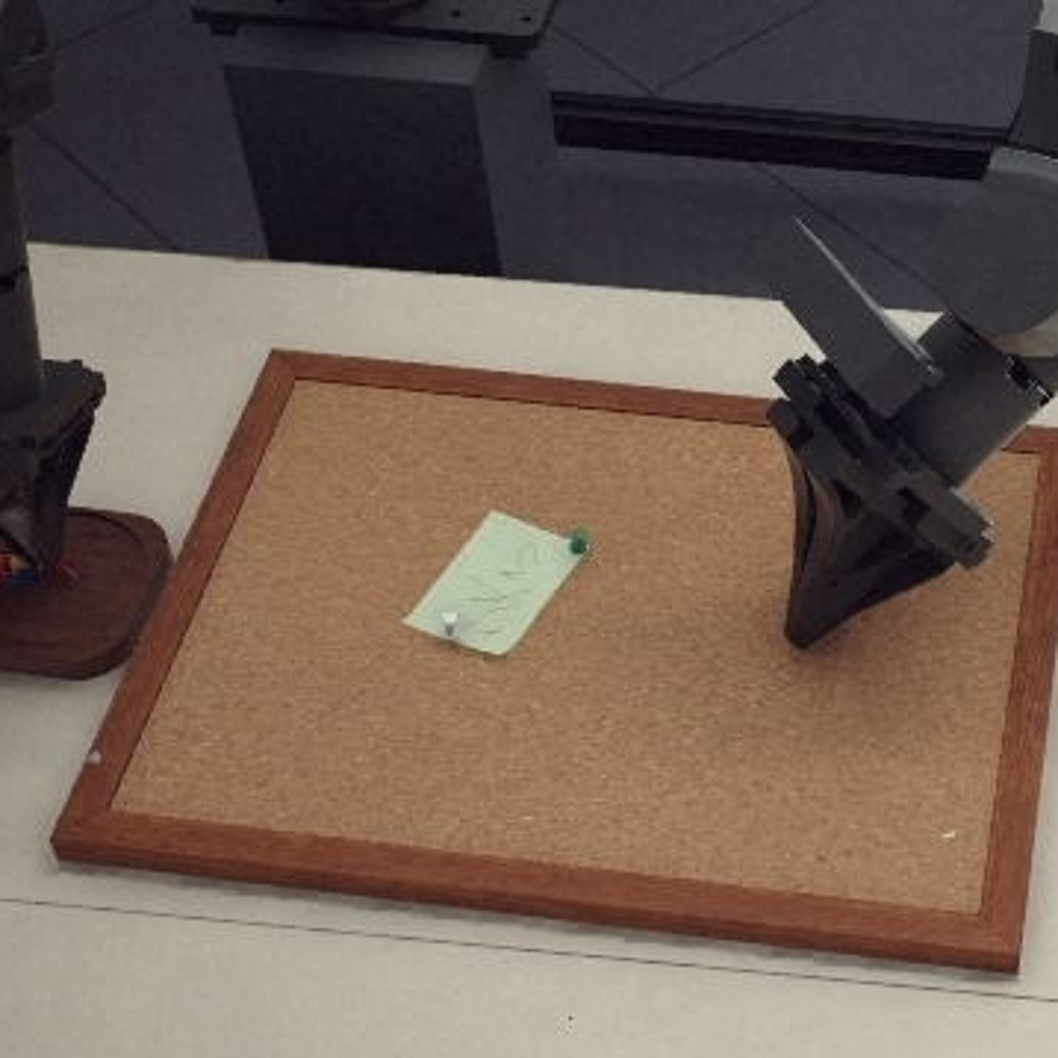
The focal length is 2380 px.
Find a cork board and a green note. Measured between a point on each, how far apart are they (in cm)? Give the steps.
Cork board: pixel (210, 723), depth ≈ 101.3 cm
Green note: pixel (499, 611), depth ≈ 105.3 cm
Difference across the image ≈ 12.6 cm
Depth difference = 105.3 − 101.3 = 4.0 cm
Total distance = √(difference across the image² + depth difference²) = √(12.6² + 4.0²) = 13.2 cm
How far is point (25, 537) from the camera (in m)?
1.005
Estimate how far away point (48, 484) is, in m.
1.008
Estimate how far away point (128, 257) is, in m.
1.230
